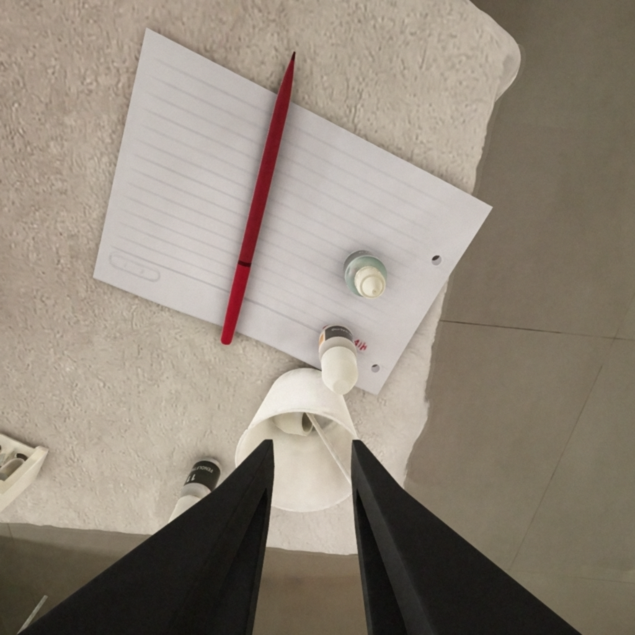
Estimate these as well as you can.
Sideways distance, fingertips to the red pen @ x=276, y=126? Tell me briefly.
Something like 20 millimetres to the left.
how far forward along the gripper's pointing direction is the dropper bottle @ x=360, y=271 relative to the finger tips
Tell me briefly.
I'd say 66 millimetres.
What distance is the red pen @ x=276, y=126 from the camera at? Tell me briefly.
Its depth is about 160 millimetres.
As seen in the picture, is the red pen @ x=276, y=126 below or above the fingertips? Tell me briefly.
The red pen @ x=276, y=126 appears above the fingertips in the picture.
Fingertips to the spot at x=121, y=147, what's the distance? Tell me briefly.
Close to 185 millimetres.
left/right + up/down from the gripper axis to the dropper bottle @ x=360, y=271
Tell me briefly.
You'd move 22 millimetres to the right and 51 millimetres up.
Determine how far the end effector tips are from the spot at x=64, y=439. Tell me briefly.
238 millimetres.
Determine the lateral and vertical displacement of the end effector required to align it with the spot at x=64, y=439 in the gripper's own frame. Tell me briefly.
It's 193 millimetres to the left and 87 millimetres down.
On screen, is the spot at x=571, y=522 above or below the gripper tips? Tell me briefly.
In the image, the spot at x=571, y=522 is below the gripper tips.
